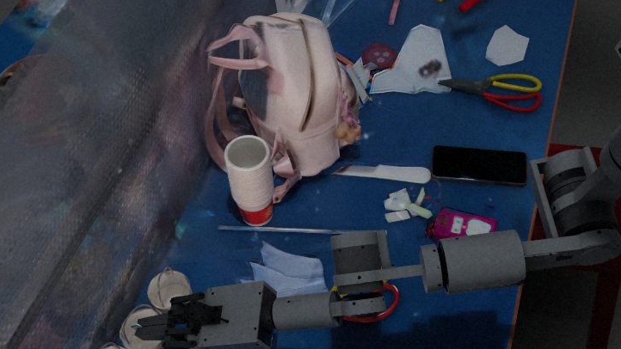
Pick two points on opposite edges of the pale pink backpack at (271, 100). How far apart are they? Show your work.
True size ≈ 29.9 cm
Edge pixels: (234, 23), (308, 176)
Size in the image = sqrt((308 - 234)^2 + (176 - 23)^2) = 170 px
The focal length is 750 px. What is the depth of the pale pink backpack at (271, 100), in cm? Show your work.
Distance = focal length * true size / size in the image = 750 * 29.9 / 170 = 131.9 cm
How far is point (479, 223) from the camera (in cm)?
123.9
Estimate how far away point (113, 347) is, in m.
1.130
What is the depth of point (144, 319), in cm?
111.5
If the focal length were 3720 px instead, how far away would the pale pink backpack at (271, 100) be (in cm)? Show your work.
Distance = focal length * true size / size in the image = 3720 * 29.9 / 170 = 654.3 cm
